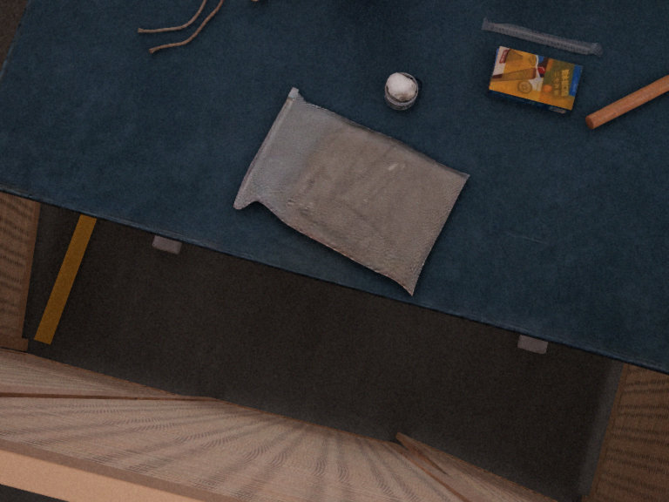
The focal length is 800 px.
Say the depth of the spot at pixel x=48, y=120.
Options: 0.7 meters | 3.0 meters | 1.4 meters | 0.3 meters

1.4 meters

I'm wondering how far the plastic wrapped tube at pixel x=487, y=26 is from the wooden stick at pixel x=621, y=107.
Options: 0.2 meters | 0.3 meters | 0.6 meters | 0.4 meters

0.3 meters

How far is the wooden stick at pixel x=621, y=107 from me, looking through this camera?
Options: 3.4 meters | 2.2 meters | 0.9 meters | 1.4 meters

1.4 meters

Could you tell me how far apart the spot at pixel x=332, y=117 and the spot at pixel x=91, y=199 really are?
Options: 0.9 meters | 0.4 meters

0.4 meters

